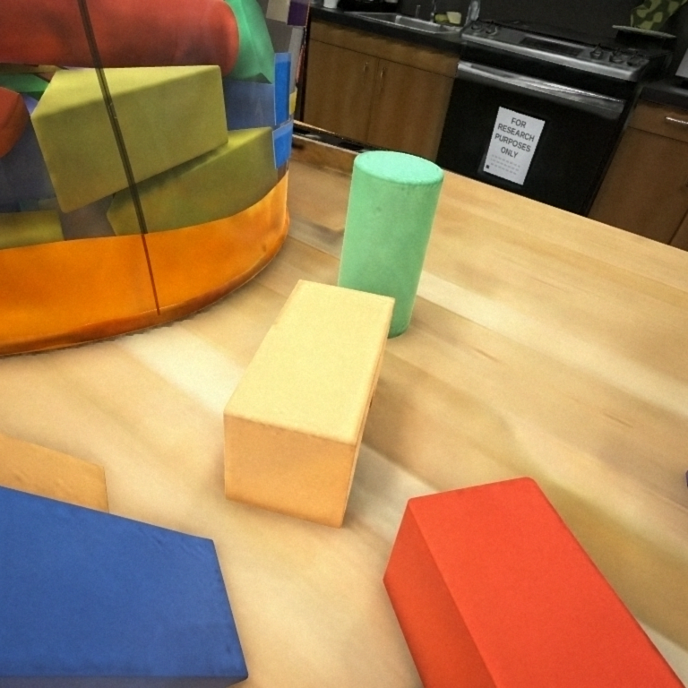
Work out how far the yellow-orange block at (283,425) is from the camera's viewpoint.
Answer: roughly 139 millimeters
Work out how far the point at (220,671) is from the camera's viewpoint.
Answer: roughly 118 millimeters
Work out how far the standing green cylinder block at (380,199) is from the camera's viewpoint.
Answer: roughly 201 millimeters
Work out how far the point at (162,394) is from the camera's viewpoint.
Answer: roughly 196 millimeters
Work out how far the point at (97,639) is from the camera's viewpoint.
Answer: roughly 100 millimeters
